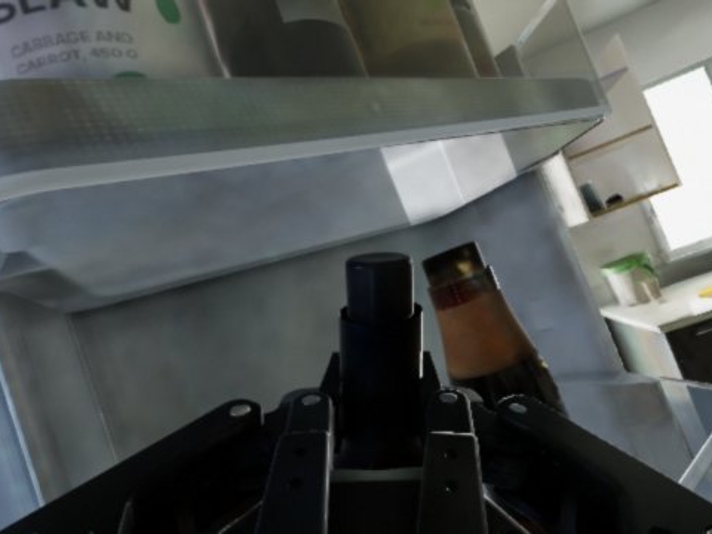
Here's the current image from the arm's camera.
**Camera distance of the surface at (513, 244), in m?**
It's roughly 0.356 m from the lens.

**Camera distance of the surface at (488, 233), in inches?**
Roughly 14.8 in from the viewpoint.

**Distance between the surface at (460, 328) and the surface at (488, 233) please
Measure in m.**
Estimated: 0.203 m.

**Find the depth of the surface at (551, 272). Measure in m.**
0.333 m or so.

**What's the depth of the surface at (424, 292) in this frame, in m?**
0.386 m or so.

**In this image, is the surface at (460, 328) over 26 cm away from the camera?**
no

